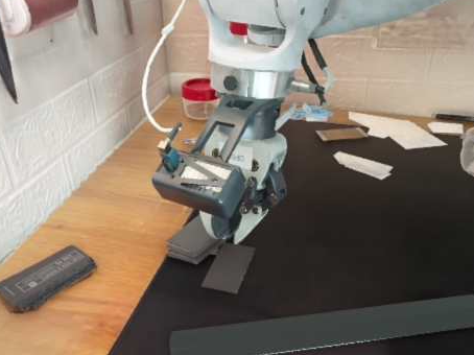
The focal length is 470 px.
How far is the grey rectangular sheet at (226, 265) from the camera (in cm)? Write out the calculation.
True size ≈ 3.9 cm
Endpoints: (214, 260), (245, 274)
Size in pixels = √((245 − 214)² + (274 − 260)²) = 34 px
Distance from the camera = focal length × true size ÷ size in pixels = 470 × 3.9 ÷ 34 = 53.9 cm
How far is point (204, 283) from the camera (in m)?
0.483
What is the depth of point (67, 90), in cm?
61.9
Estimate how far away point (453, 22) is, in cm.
78.1
